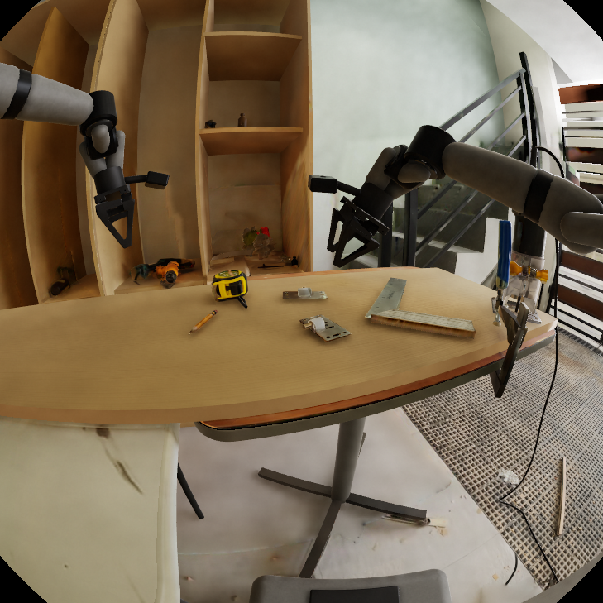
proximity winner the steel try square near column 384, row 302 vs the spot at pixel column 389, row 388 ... The spot at pixel column 389, row 388
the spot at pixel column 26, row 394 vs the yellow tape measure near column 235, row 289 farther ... The yellow tape measure near column 235, row 289
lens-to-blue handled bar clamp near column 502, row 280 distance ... 33.0 cm
